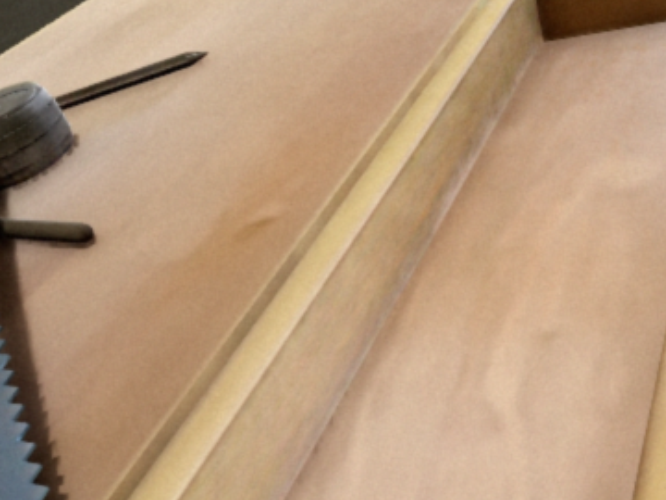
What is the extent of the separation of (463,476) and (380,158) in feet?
0.427

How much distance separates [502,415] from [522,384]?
1.3cm

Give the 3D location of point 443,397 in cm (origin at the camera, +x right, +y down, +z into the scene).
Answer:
(3.3, 4.4, 22.4)

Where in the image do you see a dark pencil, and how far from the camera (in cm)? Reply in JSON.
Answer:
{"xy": [80, 97], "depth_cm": 46.8}

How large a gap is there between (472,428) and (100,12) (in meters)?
0.600

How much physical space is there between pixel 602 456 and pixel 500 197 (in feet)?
0.456

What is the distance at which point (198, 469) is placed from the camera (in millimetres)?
183

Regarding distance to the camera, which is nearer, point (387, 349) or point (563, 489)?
point (563, 489)

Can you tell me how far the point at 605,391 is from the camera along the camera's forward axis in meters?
0.204

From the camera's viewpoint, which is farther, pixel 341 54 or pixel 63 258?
pixel 341 54

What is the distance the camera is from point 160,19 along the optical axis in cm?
58.9

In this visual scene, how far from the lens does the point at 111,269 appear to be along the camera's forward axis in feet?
0.906

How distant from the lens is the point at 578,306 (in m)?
0.236

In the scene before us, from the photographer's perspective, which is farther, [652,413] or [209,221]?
[209,221]

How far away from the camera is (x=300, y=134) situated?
1.040ft

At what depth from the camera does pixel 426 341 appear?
248 mm

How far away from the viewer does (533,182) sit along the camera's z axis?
1.001ft

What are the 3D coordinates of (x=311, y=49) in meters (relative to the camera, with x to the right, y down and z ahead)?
(-0.010, -0.102, 0.404)
